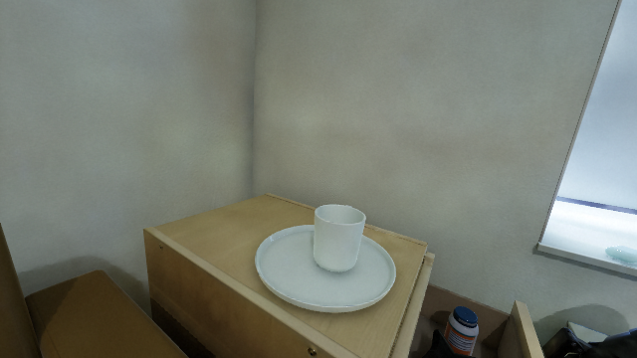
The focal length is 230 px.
Prompt: Let's figure out how wide the white mug is. Use millimetres.
Response: Approximately 81 millimeters

Prompt: From where this photo was taken, how far away is the white mug (millimetres)?
Response: Approximately 384 millimeters

Prompt: Give me the range from the camera to the white plate. Use millimetres.
Response: Approximately 394 millimeters

Prompt: How long is the white mug please (millimetres)?
Response: Approximately 125 millimeters

